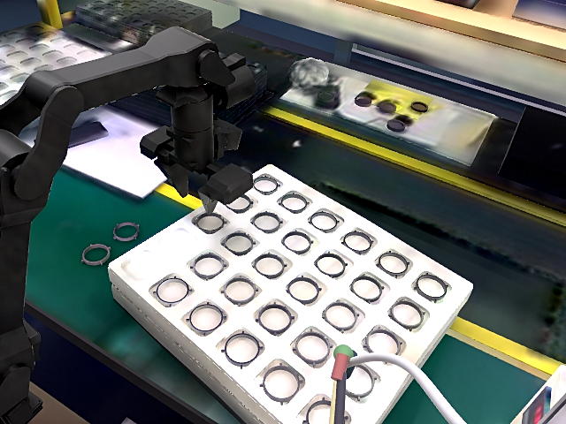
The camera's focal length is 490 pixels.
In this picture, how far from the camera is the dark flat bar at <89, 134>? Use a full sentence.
The dark flat bar at <89, 134> lies at roughly 1131 millimeters from the camera.
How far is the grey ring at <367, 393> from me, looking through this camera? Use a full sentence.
Measured from the camera, the grey ring at <367, 393> is 601 millimeters away.
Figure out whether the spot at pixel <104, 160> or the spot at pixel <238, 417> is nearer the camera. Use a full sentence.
The nearer to the camera, of the spot at pixel <238, 417> and the spot at pixel <104, 160>, is the spot at pixel <238, 417>.
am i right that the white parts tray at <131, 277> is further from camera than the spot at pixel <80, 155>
no
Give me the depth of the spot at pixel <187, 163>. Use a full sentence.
The range from the camera to the spot at pixel <187, 163> is 693 millimeters.
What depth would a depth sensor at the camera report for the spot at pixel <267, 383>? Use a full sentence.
The spot at pixel <267, 383> has a depth from the camera of 608 millimeters.
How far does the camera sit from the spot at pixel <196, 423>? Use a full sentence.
The camera sees the spot at pixel <196, 423> at a depth of 701 millimeters.
